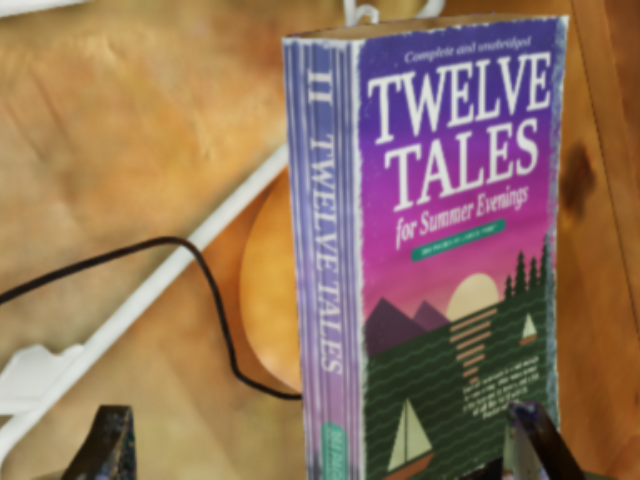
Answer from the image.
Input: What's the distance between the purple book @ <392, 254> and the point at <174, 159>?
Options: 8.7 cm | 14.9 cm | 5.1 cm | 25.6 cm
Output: 8.7 cm
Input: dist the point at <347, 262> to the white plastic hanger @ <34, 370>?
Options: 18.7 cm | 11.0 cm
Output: 11.0 cm
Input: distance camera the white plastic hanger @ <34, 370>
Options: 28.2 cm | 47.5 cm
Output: 28.2 cm
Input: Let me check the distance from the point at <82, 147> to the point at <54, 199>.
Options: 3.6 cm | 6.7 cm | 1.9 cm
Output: 1.9 cm
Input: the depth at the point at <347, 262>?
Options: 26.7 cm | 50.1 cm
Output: 26.7 cm
